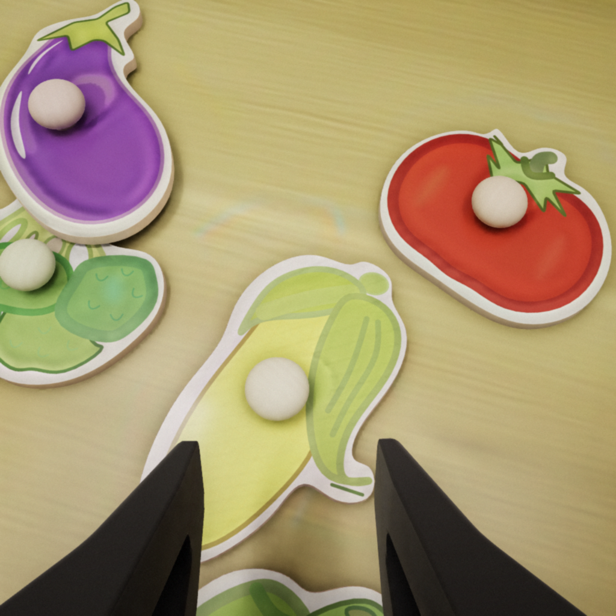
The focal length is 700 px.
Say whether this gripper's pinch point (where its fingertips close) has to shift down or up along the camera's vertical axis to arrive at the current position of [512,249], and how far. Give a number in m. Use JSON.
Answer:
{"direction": "up", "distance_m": 0.041}

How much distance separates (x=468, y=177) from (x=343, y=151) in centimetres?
3.4

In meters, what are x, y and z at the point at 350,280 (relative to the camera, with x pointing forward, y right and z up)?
(0.170, 0.010, 0.007)

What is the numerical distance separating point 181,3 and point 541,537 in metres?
0.174

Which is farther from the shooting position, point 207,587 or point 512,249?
point 512,249

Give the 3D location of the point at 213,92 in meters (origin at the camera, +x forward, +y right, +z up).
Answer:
(0.194, -0.026, 0.060)

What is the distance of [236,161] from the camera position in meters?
0.186

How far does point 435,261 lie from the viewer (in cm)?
17.2

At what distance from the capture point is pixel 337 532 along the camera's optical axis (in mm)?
152

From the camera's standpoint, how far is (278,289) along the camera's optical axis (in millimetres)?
169

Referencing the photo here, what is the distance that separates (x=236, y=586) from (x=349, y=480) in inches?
1.28

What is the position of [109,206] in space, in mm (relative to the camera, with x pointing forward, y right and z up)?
(171, -49, 25)

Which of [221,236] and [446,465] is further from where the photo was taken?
[221,236]

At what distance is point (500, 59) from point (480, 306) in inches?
3.09

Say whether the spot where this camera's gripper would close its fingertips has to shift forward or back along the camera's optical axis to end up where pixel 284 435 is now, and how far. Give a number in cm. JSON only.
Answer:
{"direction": "forward", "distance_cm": 4.1}

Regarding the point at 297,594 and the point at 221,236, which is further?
the point at 221,236

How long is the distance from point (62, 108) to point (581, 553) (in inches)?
6.27

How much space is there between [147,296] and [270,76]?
74 mm

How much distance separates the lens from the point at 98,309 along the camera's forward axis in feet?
0.546

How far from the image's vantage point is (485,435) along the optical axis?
0.526 ft

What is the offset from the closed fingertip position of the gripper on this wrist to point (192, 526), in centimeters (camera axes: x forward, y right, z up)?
(-1.0, -1.4, -0.6)

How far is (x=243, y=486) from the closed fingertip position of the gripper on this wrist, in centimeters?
4.0

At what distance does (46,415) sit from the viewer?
0.528ft

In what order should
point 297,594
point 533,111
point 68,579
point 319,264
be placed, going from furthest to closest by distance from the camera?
1. point 533,111
2. point 319,264
3. point 297,594
4. point 68,579

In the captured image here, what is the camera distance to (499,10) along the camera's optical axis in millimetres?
206

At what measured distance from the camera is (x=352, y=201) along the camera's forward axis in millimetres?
182

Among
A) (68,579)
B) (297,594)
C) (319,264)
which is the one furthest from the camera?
(319,264)
